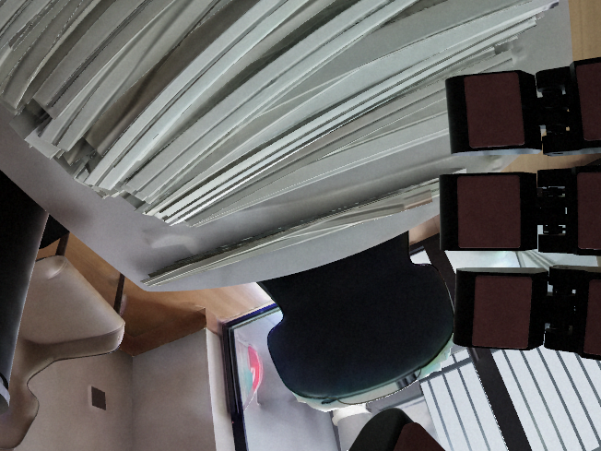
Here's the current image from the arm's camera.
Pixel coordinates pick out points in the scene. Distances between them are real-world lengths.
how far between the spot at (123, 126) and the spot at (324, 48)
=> 19.3cm
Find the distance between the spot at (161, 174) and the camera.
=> 45.4cm
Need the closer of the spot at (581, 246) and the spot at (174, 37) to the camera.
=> The spot at (581, 246)
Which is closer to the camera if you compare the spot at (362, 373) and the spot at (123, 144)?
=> The spot at (123, 144)
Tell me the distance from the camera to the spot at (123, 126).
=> 37.0cm
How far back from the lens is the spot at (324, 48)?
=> 38.3cm
